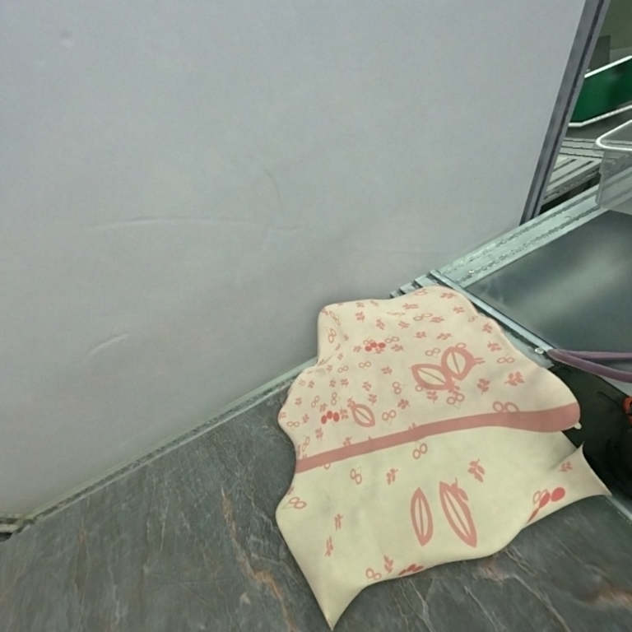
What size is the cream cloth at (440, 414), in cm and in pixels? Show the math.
Actual span: about 28.9 cm
Edges: (289, 487), (542, 366)
Span in the image = sqrt((542 - 289)^2 + (487 - 366)^2) = 280 px
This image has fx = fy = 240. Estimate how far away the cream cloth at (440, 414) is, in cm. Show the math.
Distance from the camera = focal length * actual span / span in the image = 240 * 28.9 / 280 = 24.8 cm
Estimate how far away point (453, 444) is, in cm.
23.3
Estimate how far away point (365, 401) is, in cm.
28.8
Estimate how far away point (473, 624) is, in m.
0.178
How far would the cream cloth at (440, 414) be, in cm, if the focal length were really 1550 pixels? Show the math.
Distance from the camera = focal length * actual span / span in the image = 1550 * 28.9 / 280 = 160.0 cm
